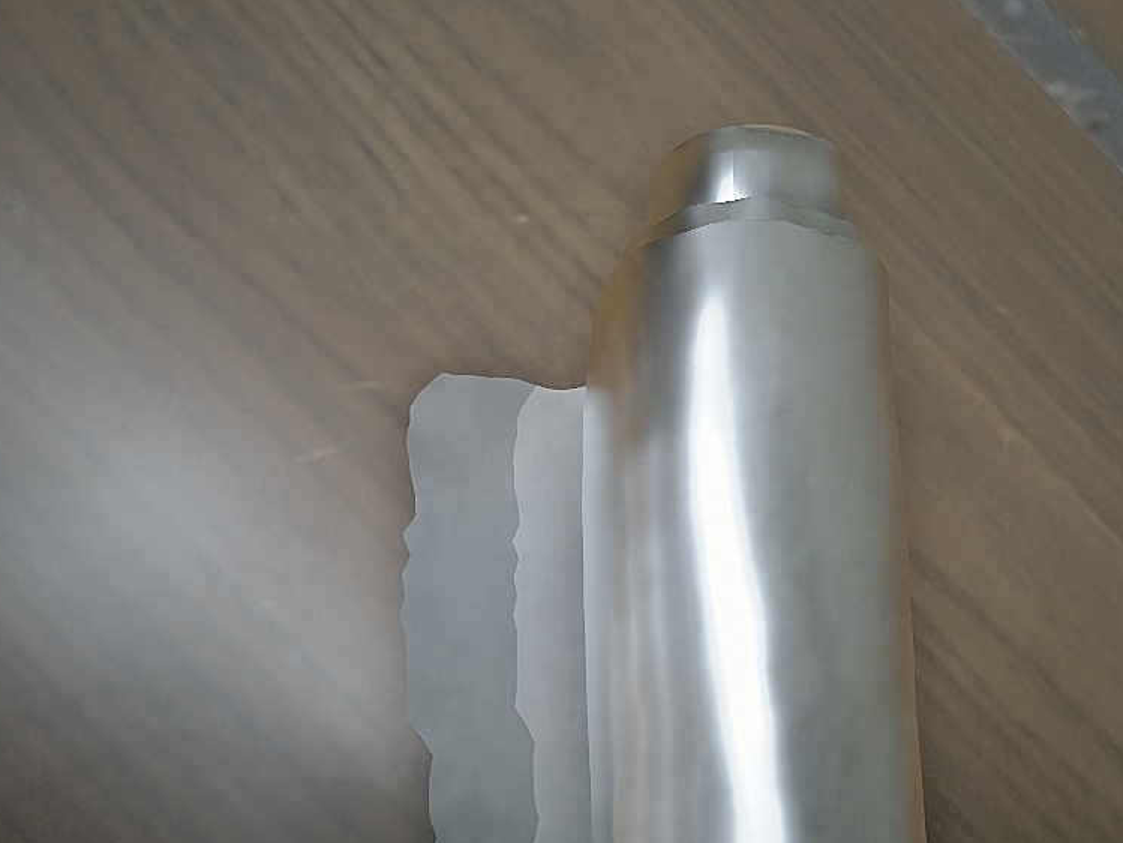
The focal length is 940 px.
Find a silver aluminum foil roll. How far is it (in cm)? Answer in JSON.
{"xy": [760, 701], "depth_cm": 12.5}
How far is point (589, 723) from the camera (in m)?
0.144
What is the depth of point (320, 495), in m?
0.168
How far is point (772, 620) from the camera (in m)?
0.127
